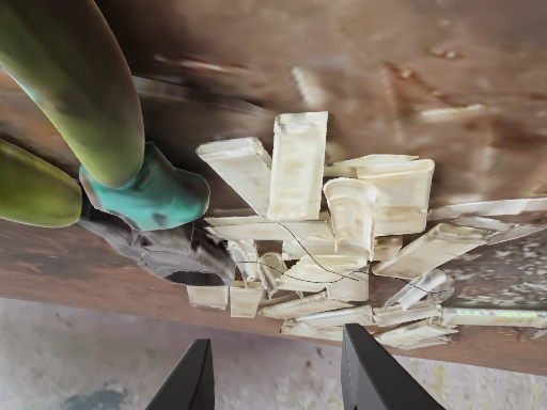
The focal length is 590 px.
front-most of point [41, 252], the green handled pliers near [139, 220] = green handled pliers near [139, 220]
front-most of point [345, 404], the slot insulator near [303, 159] = point [345, 404]
front-most of point [502, 30], point [274, 104] = point [502, 30]
front-most of point [335, 116], point [349, 25] = point [349, 25]
measured distance the green handled pliers near [139, 220] to point [345, 404] (centimeters) = 7.2
point [527, 394] distance to camera (centimeters) = 38.7
